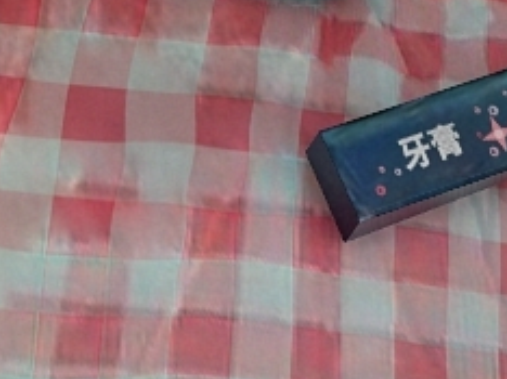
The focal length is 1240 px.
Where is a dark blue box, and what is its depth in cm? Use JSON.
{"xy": [460, 157], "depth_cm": 65.3}
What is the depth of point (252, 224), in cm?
65.2
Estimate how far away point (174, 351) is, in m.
0.618
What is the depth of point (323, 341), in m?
0.638
